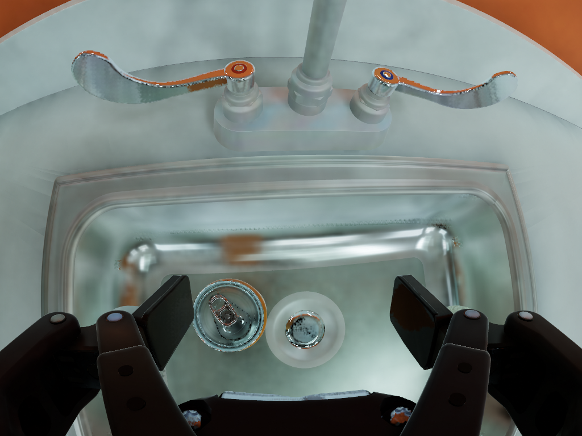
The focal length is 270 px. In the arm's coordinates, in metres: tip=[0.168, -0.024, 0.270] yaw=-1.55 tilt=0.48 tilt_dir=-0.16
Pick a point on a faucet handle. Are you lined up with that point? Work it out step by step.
Faucet handle: pixel (102, 74)
Spot straight below the gripper: (276, 293)
Error right in the image ≈ -0.114 m
Error up in the image ≈ 0.109 m
Image right, in the arm's axes = (cos(yaw), sin(yaw)) = (cos(-1.55), sin(-1.55)) = (0.021, -1.000)
Image up, in the arm's axes = (-sin(yaw), cos(yaw)) = (1.000, 0.021)
Move = error right × image right + error up × image up = -0.114 × (0.021, -1.000) + 0.109 × (1.000, 0.021) = (0.107, 0.116) m
New position = tip + move = (0.168, -0.024) + (0.107, 0.116) = (0.275, 0.092) m
Distance to move = √(0.107² + 0.116²) = 0.158 m
Lined up (within 0.02 m)? 0.158 ≥ 0.02, so no
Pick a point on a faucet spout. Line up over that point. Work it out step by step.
Faucet spout: pixel (332, 20)
Spot straight below the gripper: (276, 293)
Error right in the image ≈ 0.019 m
Error up in the image ≈ 0.135 m
Image right, in the arm's axes = (cos(yaw), sin(yaw)) = (cos(-1.55), sin(-1.55)) = (0.021, -1.000)
Image up, in the arm's axes = (-sin(yaw), cos(yaw)) = (1.000, 0.021)
Move = error right × image right + error up × image up = 0.019 × (0.021, -1.000) + 0.135 × (1.000, 0.021) = (0.135, -0.016) m
New position = tip + move = (0.168, -0.024) + (0.135, -0.016) = (0.303, -0.040) m
Distance to move = √(0.135² + (-0.016)²) = 0.136 m
Lined up to begin with (within 0.02 m)? 0.136 ≥ 0.02, so no
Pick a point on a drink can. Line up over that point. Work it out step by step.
Drink can: pixel (223, 305)
Spot straight below the gripper: (276, 293)
Error right in the image ≈ -0.042 m
Error up in the image ≈ -0.011 m
Image right, in the arm's axes = (cos(yaw), sin(yaw)) = (cos(-1.55), sin(-1.55)) = (0.021, -1.000)
Image up, in the arm's axes = (-sin(yaw), cos(yaw)) = (1.000, 0.021)
Move = error right × image right + error up × image up = -0.042 × (0.021, -1.000) + (-0.011) × (1.000, 0.021) = (-0.012, 0.042) m
New position = tip + move = (0.168, -0.024) + (-0.012, 0.042) = (0.156, 0.018) m
Distance to move = √((-0.012)² + 0.042²) = 0.044 m
Lined up to begin with (within 0.02 m)? 0.044 ≥ 0.02, so no
